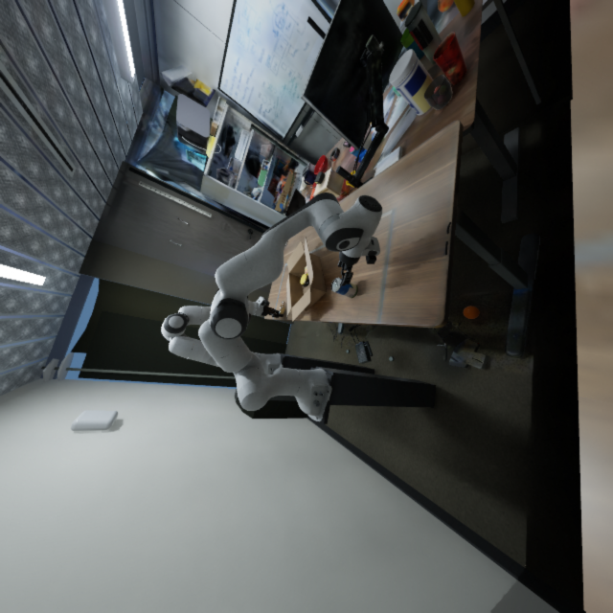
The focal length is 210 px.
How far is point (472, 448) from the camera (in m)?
1.155
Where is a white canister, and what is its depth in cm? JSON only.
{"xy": [410, 70], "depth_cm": 85.7}
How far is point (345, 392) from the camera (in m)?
0.986
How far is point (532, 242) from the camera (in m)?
1.135
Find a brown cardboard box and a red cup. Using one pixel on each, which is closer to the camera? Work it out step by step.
Brown cardboard box: pixel (294, 293), depth ~ 132.4 cm
Red cup: pixel (449, 48), depth ~ 78.5 cm
Depths: 78.5 < 132.4
Closer: red cup
